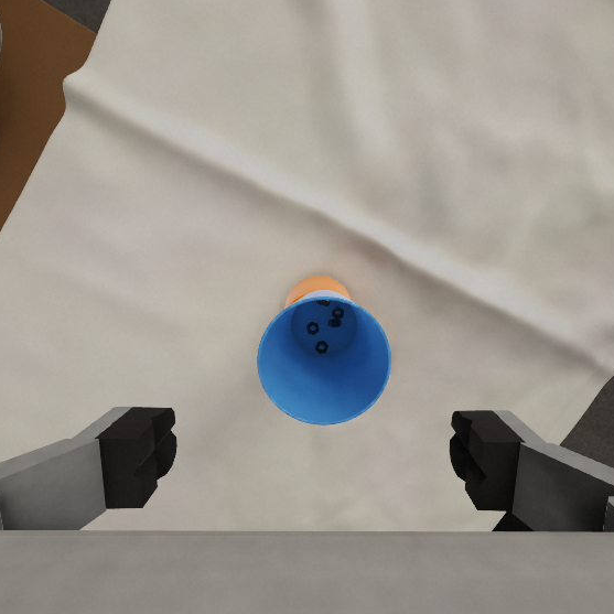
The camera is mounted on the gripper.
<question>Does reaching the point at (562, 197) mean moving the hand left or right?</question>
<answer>Right</answer>
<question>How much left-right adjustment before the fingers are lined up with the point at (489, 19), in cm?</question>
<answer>14.4 cm right</answer>
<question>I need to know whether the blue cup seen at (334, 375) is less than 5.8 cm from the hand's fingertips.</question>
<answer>No</answer>
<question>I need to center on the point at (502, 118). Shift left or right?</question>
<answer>Right</answer>
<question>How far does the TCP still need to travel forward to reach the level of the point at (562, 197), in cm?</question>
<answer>21.2 cm</answer>
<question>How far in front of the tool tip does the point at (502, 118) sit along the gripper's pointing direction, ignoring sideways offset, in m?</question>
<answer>0.213 m</answer>
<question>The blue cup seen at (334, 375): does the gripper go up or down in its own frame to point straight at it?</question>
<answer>Down</answer>
